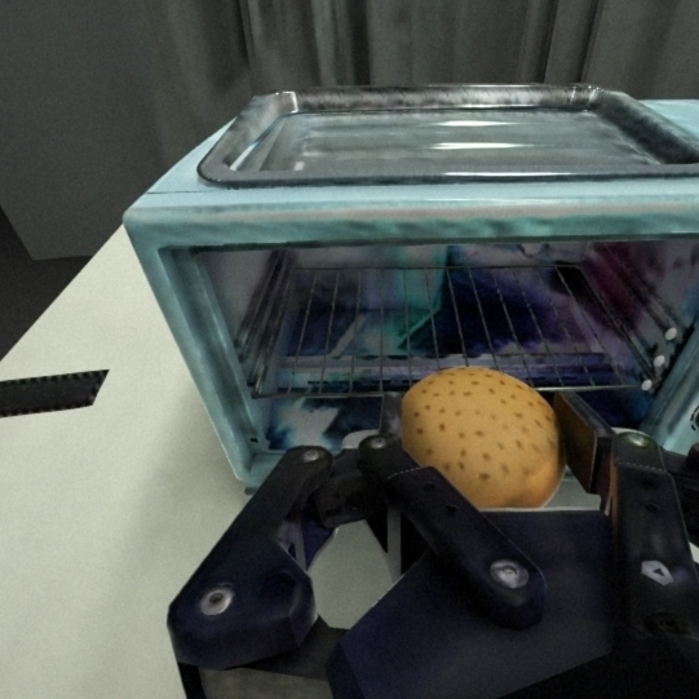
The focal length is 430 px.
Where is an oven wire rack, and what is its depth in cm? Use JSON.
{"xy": [561, 389], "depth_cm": 24.9}
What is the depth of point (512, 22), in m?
1.168
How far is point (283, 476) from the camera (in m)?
0.108
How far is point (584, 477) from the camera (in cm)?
14.0
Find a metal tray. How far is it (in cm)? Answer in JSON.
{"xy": [641, 138], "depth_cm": 23.3}
